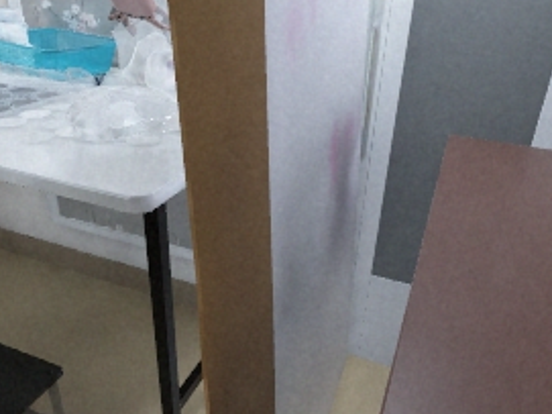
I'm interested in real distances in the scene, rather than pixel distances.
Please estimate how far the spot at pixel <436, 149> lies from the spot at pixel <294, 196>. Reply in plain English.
Just about 54.6 cm.
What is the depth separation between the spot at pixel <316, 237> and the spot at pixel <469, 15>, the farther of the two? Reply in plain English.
It's 12.8 cm deeper.
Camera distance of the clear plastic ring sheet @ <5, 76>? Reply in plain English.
Roughly 110.9 cm from the viewpoint.
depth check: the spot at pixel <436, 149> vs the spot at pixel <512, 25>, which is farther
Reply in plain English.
Looks like the spot at pixel <436, 149>.
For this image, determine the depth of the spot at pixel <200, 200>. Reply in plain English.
Roughly 36.9 cm from the viewpoint.
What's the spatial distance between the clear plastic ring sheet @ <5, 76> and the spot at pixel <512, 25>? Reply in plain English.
Around 109.3 cm.
